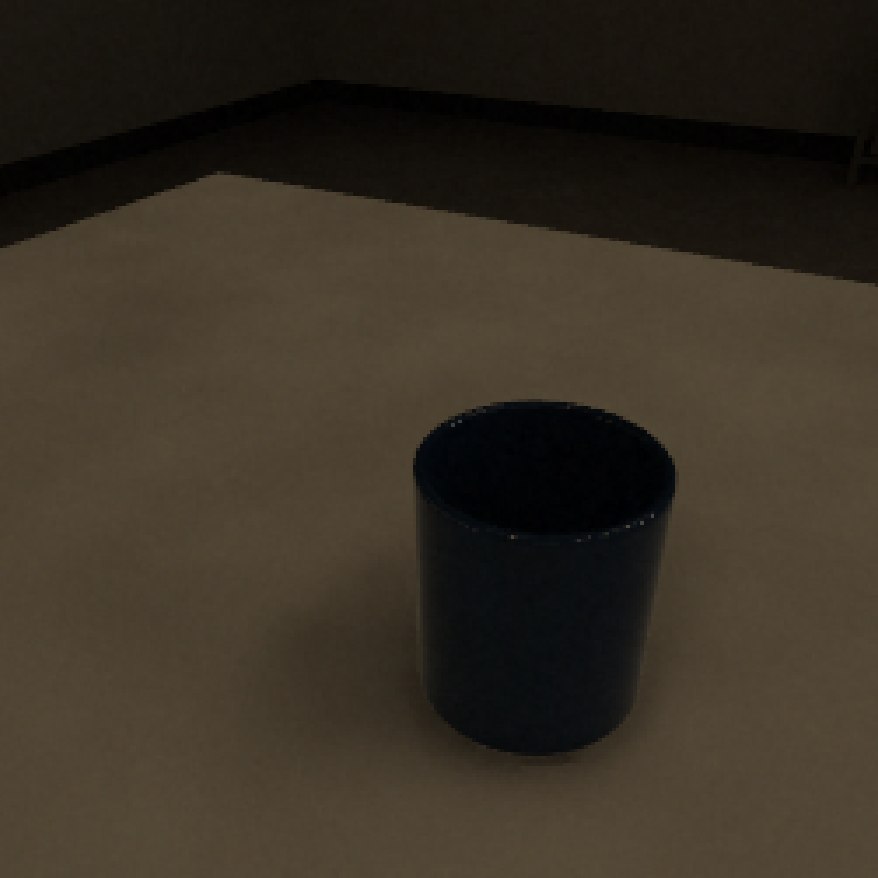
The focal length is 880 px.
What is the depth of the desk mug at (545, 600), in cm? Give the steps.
Real size ≈ 11.8 cm
Opposite edges: (545, 402), (545, 755)
Apparent size = 755 - 402 = 353 px
Depth = focal length × real size / apparent size = 880 × 11.8 / 353 = 29.4 cm
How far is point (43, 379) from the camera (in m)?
0.523
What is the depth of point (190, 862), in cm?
26.7
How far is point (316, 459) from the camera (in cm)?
45.0
